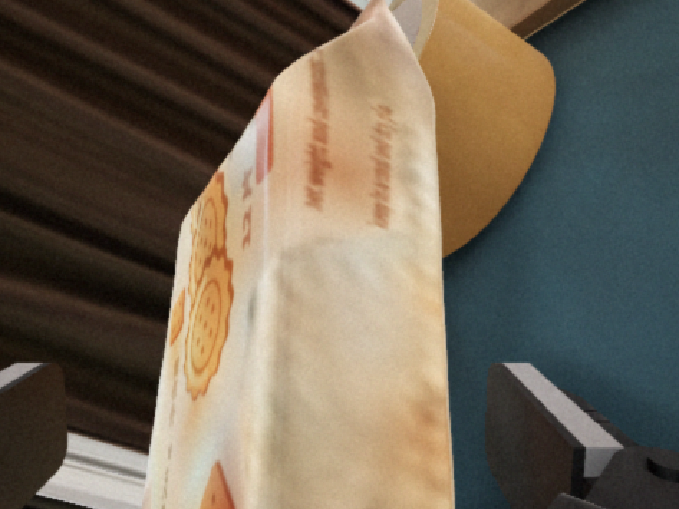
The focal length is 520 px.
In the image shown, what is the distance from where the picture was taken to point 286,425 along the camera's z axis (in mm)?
81

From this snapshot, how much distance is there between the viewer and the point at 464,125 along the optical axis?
154 millimetres

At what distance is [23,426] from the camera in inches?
3.57

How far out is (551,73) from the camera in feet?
0.561

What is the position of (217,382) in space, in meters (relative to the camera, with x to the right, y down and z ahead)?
(-0.025, 0.026, 0.105)

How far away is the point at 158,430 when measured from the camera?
0.148 m

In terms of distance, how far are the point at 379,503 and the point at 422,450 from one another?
0.47 inches

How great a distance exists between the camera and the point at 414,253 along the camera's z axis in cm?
10.3

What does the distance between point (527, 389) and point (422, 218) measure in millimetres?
38

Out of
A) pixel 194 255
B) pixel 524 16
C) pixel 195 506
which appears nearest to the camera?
pixel 195 506

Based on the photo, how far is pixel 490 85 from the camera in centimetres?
15.5

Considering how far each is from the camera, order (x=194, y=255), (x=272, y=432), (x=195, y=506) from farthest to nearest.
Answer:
(x=194, y=255), (x=195, y=506), (x=272, y=432)

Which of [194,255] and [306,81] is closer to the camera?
[306,81]

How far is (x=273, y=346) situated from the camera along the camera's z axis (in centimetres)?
8.6

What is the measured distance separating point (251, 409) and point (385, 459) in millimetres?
23

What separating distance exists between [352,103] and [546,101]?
8.6cm

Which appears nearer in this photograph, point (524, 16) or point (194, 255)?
point (194, 255)

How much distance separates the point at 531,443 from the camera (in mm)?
82

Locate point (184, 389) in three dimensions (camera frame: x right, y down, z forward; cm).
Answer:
(-3.9, 3.4, 12.9)

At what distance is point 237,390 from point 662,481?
0.064 metres

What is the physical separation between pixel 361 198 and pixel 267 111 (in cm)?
2.6

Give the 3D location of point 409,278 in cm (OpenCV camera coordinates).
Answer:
(1.4, 0.5, 10.1)
